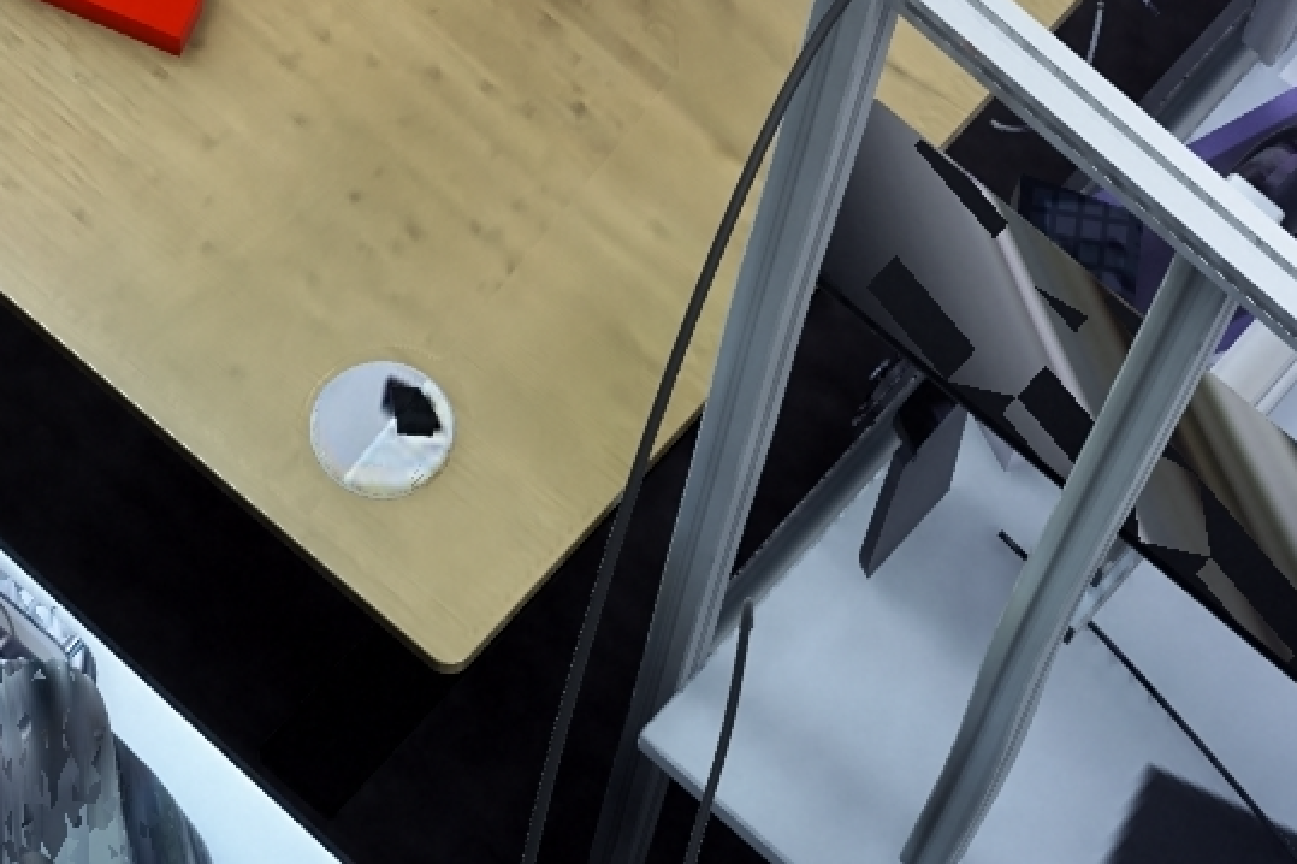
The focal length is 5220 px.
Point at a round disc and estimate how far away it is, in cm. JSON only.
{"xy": [347, 429], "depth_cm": 335.2}
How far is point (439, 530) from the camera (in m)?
3.33
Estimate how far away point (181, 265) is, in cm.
339.1
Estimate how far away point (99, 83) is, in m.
3.44
